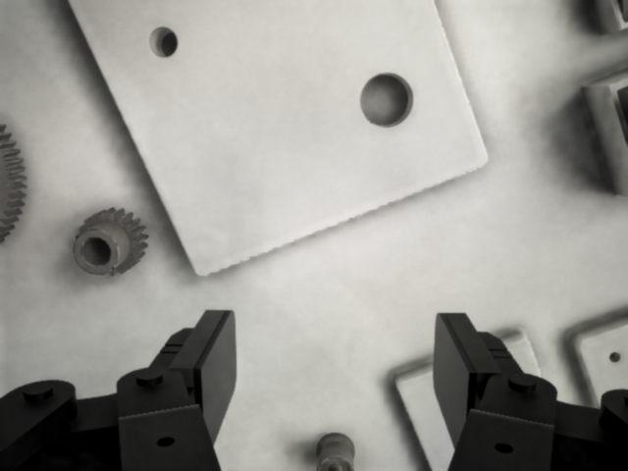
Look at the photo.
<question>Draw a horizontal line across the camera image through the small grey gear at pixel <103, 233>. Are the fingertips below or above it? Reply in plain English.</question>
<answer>In the camera image, the fingertips are below the small grey gear at pixel <103, 233>.</answer>
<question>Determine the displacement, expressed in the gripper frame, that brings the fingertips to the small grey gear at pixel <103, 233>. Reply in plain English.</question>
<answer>The hand-frame displacement from the fingertips to the small grey gear at pixel <103, 233> is 7.6 cm left, 2.0 cm up and 4.7 cm forward.</answer>
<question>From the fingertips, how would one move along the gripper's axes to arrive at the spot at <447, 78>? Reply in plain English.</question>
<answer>The fingertips will meet the spot at <447, 78> after a gripper-frame move of 3.5 cm right, 6.9 cm up and 5.4 cm forward.</answer>
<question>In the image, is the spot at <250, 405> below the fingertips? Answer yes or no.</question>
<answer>Yes.</answer>
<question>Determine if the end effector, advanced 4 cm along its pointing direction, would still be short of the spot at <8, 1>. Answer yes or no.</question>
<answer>Yes.</answer>
